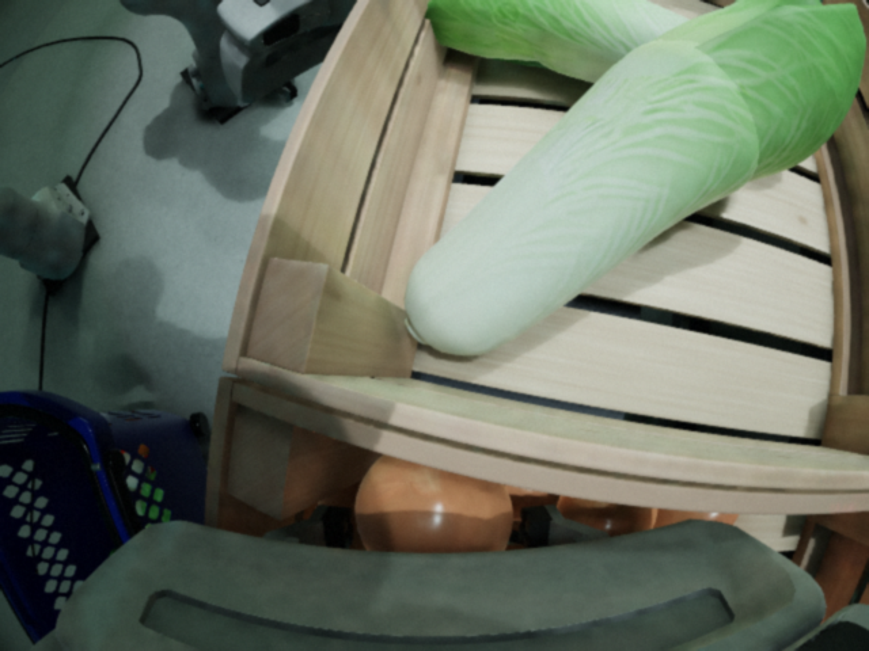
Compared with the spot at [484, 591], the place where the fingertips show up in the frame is higher.
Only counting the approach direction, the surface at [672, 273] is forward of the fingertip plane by 52 mm.
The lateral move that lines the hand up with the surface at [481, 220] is 20 mm to the right.
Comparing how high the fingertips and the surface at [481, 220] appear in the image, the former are lower.
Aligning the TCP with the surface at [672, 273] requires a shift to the right.
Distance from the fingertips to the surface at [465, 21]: 293 mm.
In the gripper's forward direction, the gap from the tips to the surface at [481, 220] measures 13 mm.
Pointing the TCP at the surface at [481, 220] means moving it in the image up.
